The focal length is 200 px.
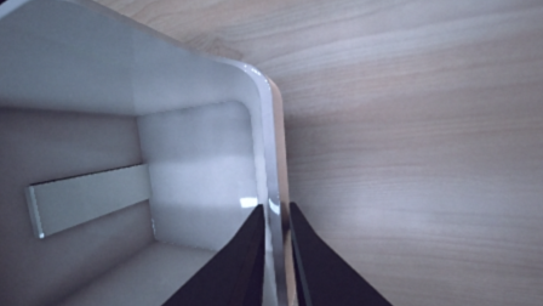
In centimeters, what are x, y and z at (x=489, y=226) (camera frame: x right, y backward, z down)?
(13.0, -11.3, 4.4)

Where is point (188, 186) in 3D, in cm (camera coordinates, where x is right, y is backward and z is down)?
(-7.0, -17.9, 2.8)

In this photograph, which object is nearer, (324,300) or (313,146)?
(324,300)

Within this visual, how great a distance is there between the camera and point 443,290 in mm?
126

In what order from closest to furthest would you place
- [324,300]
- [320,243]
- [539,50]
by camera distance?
[324,300]
[320,243]
[539,50]

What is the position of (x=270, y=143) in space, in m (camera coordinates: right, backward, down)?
(0.000, -0.088, -0.004)

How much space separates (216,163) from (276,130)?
9.0 centimetres

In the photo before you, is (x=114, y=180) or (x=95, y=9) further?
(x=114, y=180)

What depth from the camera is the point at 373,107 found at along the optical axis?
0.419 feet

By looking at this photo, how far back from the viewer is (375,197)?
134mm

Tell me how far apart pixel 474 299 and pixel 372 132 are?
12.2cm

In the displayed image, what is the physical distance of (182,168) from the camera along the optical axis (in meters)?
0.179

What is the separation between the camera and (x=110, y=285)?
0.487 feet

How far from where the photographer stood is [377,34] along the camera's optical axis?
0.122m

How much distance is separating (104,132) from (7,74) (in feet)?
0.312

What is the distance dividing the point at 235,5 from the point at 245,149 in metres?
0.109

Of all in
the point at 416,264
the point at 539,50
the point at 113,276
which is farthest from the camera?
the point at 113,276

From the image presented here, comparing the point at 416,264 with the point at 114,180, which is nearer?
the point at 416,264

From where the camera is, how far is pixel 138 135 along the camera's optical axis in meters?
0.191

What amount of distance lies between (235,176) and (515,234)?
17.9 cm

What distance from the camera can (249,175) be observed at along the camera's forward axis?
0.157 meters

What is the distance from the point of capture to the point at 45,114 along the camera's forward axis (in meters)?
0.137

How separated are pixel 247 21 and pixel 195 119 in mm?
85
